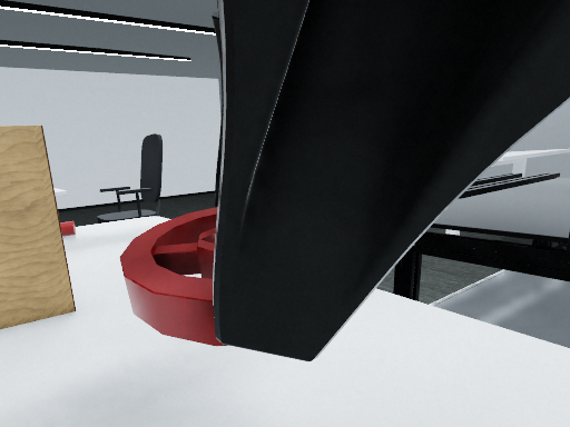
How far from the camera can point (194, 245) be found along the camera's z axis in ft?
0.335

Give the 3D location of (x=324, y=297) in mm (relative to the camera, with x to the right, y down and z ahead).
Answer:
(5, 16, 62)

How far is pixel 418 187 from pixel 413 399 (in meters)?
0.127

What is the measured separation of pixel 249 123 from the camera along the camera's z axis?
4.5cm

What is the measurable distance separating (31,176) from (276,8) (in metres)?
0.229

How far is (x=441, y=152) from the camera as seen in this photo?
0.175 ft

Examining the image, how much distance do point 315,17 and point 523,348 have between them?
20.4cm

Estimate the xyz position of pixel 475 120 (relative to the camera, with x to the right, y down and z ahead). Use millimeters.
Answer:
(21, -10, 50)

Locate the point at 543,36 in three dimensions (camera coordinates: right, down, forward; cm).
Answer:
(2.4, -1.7, 4.5)

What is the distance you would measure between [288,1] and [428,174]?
0.097ft

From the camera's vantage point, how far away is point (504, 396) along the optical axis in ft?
0.510

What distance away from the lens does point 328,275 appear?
2.40 inches

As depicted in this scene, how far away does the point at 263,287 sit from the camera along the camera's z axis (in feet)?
0.195

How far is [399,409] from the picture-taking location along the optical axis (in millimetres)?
142

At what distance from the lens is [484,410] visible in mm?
145

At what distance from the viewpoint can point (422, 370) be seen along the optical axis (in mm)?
170
